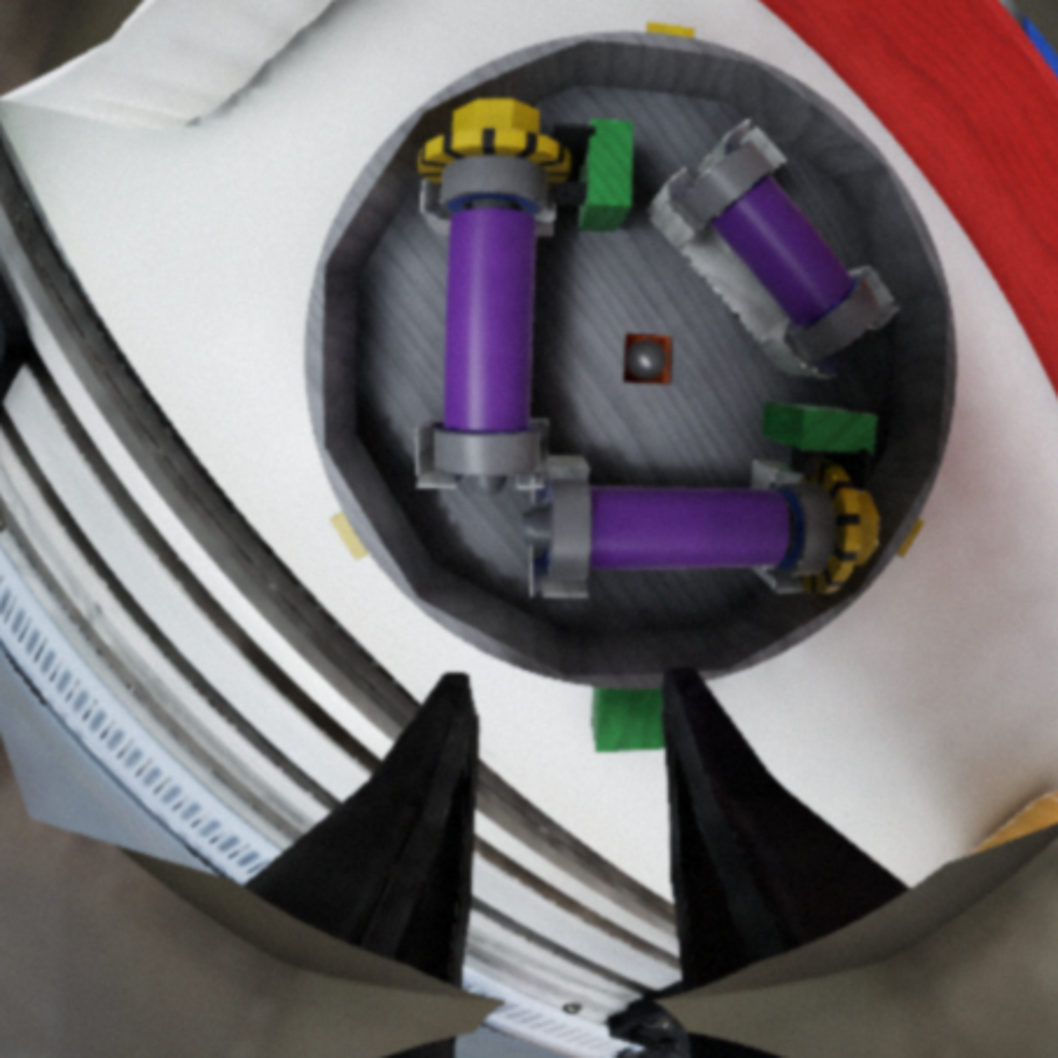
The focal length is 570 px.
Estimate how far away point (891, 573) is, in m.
0.174
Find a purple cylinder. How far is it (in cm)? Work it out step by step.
Pixel: (484, 391)
Edges: (446, 314), (532, 317)
Span in the image = sqrt((532 - 446)^2 + (317 - 314)^2) = 86 px
Actual span ≈ 1.7 cm
Distance = focal length * actual span / span in the image = 570 * 1.7 / 86 = 11.3 cm
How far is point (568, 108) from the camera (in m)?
0.118
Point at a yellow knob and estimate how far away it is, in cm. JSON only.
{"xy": [482, 124], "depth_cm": 9.5}
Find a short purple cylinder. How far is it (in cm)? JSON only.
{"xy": [795, 276], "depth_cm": 10.7}
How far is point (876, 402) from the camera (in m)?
0.141
